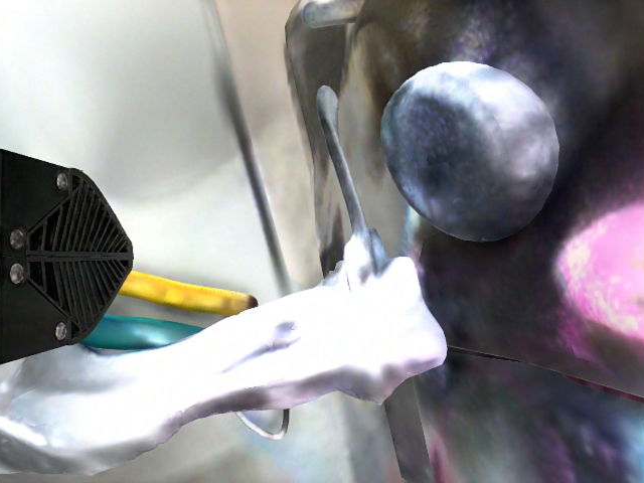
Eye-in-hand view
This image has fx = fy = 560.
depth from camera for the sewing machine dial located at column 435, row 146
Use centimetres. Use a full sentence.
Relative to the camera, the sewing machine dial located at column 435, row 146 sits at a depth of 15.8 centimeters.
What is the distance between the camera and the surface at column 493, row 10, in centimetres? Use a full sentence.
From the viewpoint of this photo, the surface at column 493, row 10 is 14.8 centimeters away.
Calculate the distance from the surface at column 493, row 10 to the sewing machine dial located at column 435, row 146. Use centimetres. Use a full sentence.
Measured in 3D, the distance from the surface at column 493, row 10 to the sewing machine dial located at column 435, row 146 is 3.8 centimeters.
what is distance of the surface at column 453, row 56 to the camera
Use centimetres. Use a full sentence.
Measured from the camera, the surface at column 453, row 56 is 16.4 centimeters away.
